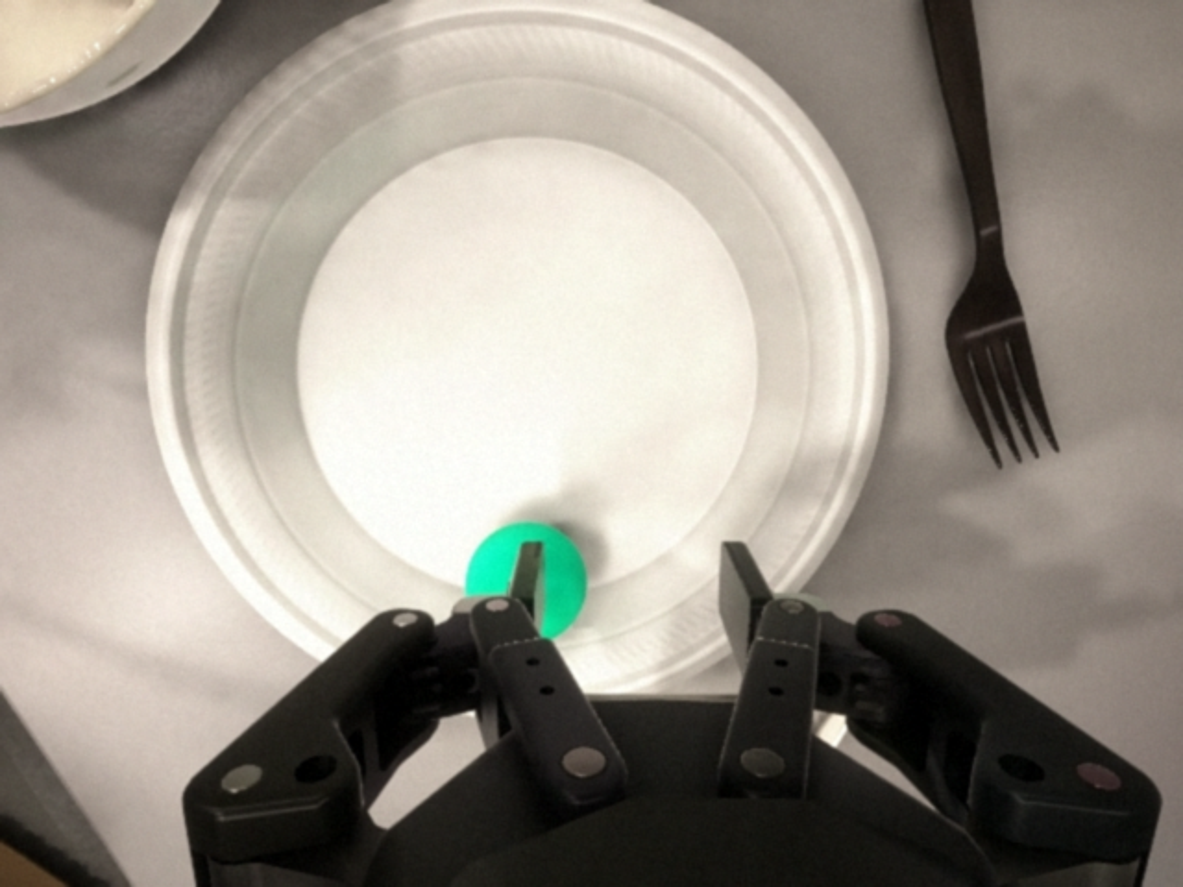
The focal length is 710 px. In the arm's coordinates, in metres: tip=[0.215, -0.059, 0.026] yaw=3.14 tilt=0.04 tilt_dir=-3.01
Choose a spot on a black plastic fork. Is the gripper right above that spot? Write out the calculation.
Black plastic fork: at (954, 24)
Spot straight below the gripper: (618, 512)
Gap right in the picture ≈ 0.101 m
Gap up in the picture ≈ 0.156 m
Picture right, in the arm's axes = (cos(yaw), sin(yaw)) = (cos(3.14), sin(3.14)) = (-1.000, 0.002)
Picture up, in the arm's axes = (-sin(yaw), cos(yaw)) = (-0.002, -1.000)
Move = gap right × picture right + gap up × picture up = 0.101 × (-1.000, 0.002) + 0.156 × (-0.002, -1.000) = (-0.101, -0.156) m
Goal = tip + move = (0.215, -0.059) + (-0.101, -0.156) = (0.114, -0.215) m
Length of the move = √((-0.101)² + (-0.156)²) = 0.186 m
Lined up (within 0.02 m)? 0.186 ≥ 0.02, so no
